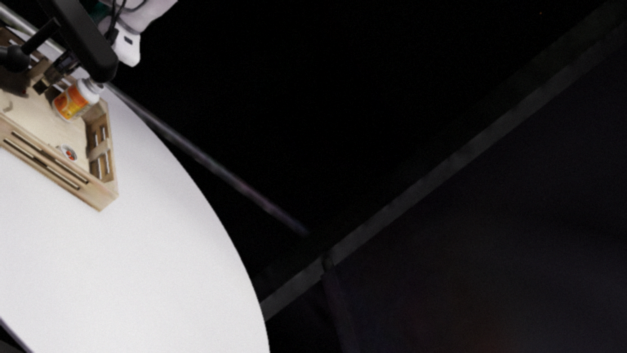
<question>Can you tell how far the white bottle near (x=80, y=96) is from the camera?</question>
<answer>7.4 feet</answer>
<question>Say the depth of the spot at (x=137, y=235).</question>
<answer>7.4 feet</answer>
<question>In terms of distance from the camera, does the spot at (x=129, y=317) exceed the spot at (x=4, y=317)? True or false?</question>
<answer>True</answer>
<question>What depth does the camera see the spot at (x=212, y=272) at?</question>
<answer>7.9 feet</answer>
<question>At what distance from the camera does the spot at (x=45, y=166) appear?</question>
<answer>6.9 feet</answer>
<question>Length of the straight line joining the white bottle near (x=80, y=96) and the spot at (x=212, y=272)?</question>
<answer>1.4 feet</answer>
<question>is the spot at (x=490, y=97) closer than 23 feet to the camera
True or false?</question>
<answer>True</answer>
